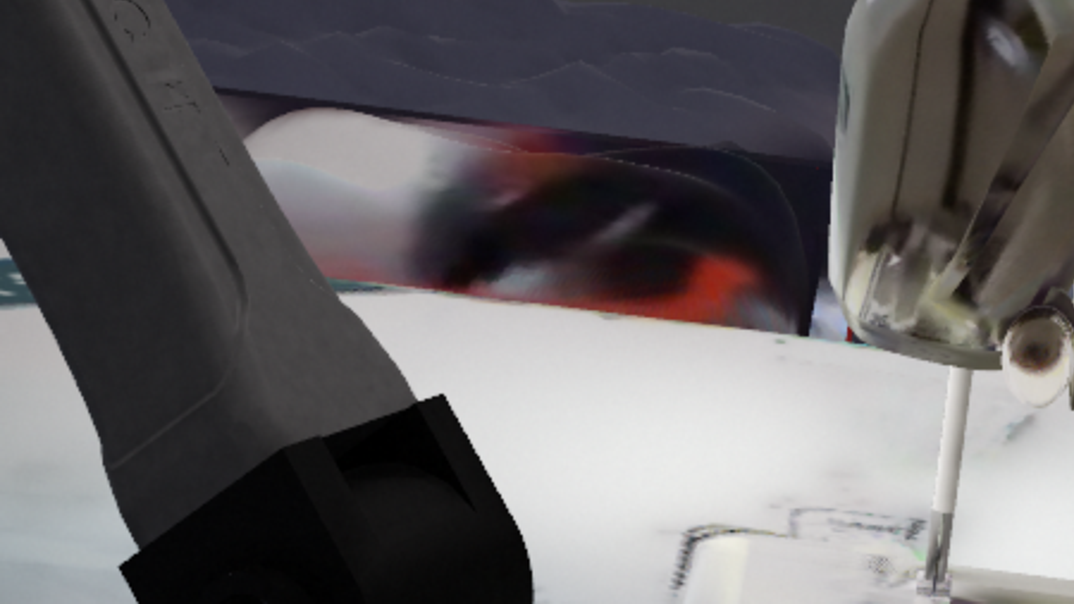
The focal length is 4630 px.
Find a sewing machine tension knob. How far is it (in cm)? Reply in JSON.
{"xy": [1046, 366], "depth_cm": 135.1}
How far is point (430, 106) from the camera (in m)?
2.362
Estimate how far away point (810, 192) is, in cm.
207.9
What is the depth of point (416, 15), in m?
2.537
